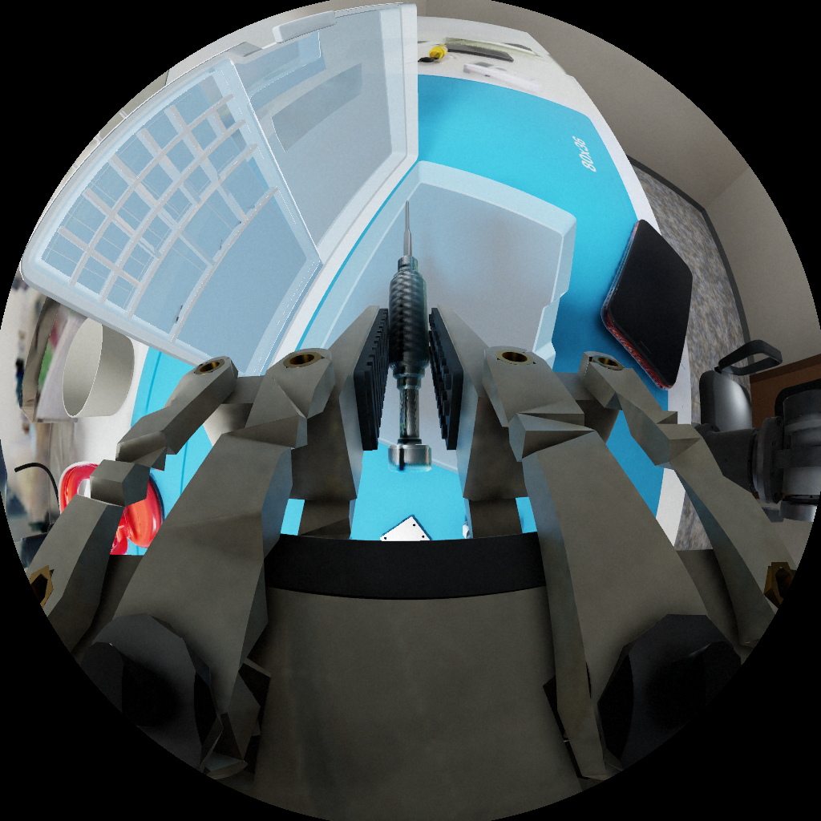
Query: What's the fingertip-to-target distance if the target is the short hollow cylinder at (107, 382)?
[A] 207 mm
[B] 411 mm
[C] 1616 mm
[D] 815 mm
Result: A
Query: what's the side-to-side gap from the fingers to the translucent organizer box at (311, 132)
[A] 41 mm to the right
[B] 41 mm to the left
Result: B
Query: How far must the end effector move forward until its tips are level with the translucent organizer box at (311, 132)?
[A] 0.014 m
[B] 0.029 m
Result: B
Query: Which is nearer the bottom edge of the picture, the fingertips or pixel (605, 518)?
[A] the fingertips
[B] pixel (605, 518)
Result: B
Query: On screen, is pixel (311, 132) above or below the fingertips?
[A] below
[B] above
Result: B
